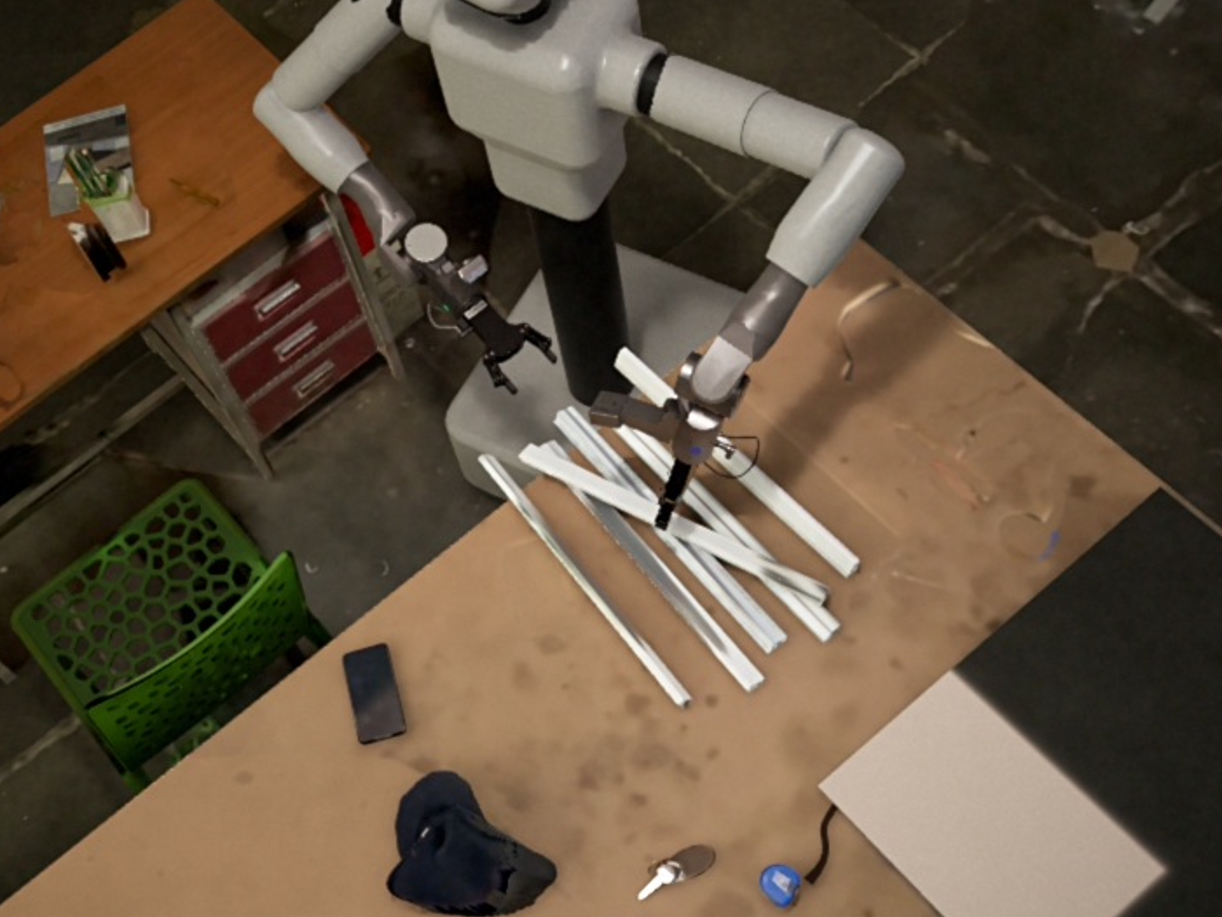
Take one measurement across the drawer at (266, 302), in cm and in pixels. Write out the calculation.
Physical size ≈ 29.5 cm
Edge pixels: (209, 345), (337, 249)
Apparent size = sqrt((337 - 209)^2 + (345 - 249)^2) = 160 px
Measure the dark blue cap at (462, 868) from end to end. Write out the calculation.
Physical size ≈ 21.3 cm
Edge pixels: (398, 808), (509, 913)
Apparent size = sqrt((509 - 398)^2 + (913 - 808)^2) = 153 px
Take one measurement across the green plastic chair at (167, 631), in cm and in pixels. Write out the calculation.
Physical size ≈ 41.4 cm
Edge pixels: (70, 706), (265, 556)
Apparent size = sqrt((265 - 70)^2 + (706 - 556)^2) = 246 px
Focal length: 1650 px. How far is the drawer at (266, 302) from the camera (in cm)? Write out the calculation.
Depth = focal length * physical size / apparent size = 1650 * 29.5 / 160 = 304.2 cm
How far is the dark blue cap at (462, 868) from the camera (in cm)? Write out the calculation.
Depth = focal length * physical size / apparent size = 1650 * 21.3 / 153 = 229.7 cm
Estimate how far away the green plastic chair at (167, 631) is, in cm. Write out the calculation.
Depth = focal length * physical size / apparent size = 1650 * 41.4 / 246 = 277.7 cm
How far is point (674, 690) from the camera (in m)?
2.27
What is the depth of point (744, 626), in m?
2.32
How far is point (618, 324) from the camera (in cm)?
287.5
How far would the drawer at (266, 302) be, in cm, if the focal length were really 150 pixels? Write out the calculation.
Depth = focal length * physical size / apparent size = 150 * 29.5 / 160 = 27.7 cm
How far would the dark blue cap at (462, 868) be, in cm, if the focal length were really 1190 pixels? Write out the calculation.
Depth = focal length * physical size / apparent size = 1190 * 21.3 / 153 = 165.7 cm
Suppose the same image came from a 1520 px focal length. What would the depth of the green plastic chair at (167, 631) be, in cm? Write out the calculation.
Depth = focal length * physical size / apparent size = 1520 * 41.4 / 246 = 255.8 cm
